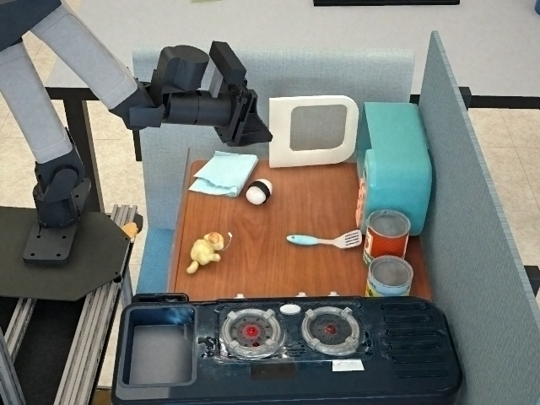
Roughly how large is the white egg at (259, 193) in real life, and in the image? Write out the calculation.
Real span ≈ 4.2 cm
Edges: (259, 179), (259, 203)
Span in pixels = 203 - 179 = 24 px
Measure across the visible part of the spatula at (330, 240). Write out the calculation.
Real span ≈ 10.5 cm
Edges: (298, 243), (361, 238)
Span in pixels = √((361 - 298)² + (243 - 238)²) = 63 px
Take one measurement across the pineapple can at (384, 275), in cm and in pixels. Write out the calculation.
Real span ≈ 6.7 cm
Edges: (367, 275), (413, 275)
Span in pixels = 413 - 367 = 46 px
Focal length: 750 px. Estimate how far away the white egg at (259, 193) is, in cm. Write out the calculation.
Distance from the camera = focal length · real span / span in pixels = 750 · 4.2 / 24 = 131.2 cm
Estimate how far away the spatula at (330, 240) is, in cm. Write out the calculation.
Distance from the camera = focal length · real span / span in pixels = 750 · 10.5 / 63 = 125.0 cm
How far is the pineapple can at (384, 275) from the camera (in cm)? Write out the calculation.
Distance from the camera = focal length · real span / span in pixels = 750 · 6.7 / 46 = 109.2 cm
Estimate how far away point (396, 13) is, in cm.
181.1
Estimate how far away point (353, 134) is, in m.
1.364
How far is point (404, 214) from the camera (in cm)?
118.1
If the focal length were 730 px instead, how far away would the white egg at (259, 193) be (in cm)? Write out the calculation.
Distance from the camera = focal length · real span / span in pixels = 730 · 4.2 / 24 = 127.8 cm
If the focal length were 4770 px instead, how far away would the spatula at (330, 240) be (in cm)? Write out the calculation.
Distance from the camera = focal length · real span / span in pixels = 4770 · 10.5 / 63 = 795.0 cm
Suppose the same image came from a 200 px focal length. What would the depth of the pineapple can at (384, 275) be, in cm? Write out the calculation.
Distance from the camera = focal length · real span / span in pixels = 200 · 6.7 / 46 = 29.1 cm
